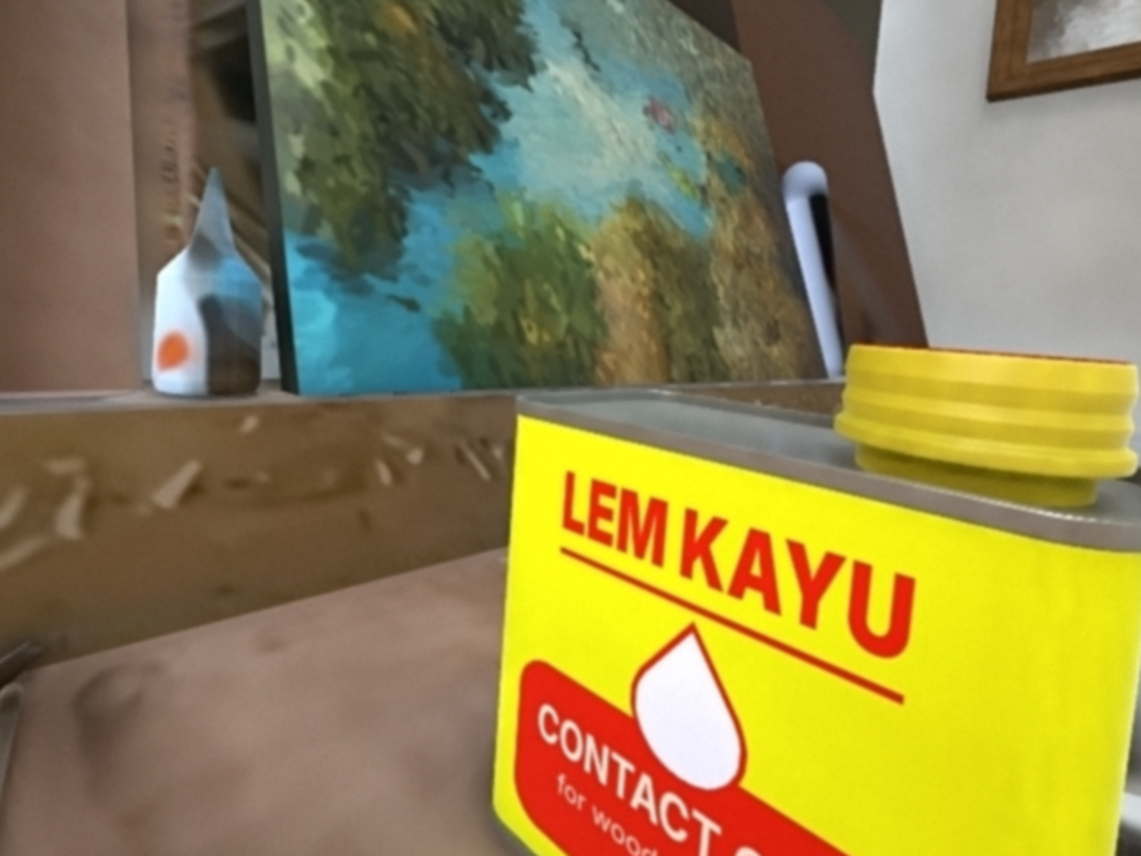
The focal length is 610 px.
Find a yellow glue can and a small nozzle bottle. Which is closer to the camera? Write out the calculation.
Yellow glue can: at (845, 671), depth ≈ 8.7 cm
Small nozzle bottle: at (200, 352), depth ≈ 24.5 cm
Depths: 8.7 < 24.5
Closer to the camera: yellow glue can
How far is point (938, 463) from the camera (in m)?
0.09
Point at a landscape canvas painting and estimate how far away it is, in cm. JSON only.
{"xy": [495, 120], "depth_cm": 41.4}
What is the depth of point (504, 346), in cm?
36.2
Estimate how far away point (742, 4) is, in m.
1.04
